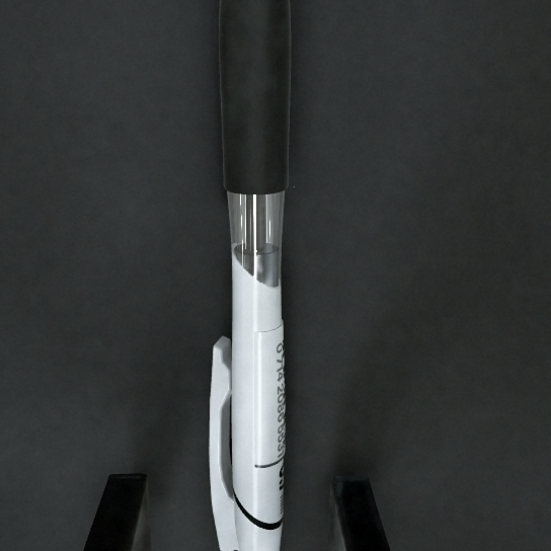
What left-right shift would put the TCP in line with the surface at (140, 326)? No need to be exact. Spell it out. Left by two centimetres
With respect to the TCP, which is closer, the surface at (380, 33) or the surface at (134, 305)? The surface at (134, 305)
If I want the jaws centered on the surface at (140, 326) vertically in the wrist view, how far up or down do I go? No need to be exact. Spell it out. Up by four centimetres
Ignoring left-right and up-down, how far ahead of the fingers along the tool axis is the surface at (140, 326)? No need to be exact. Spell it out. One centimetre
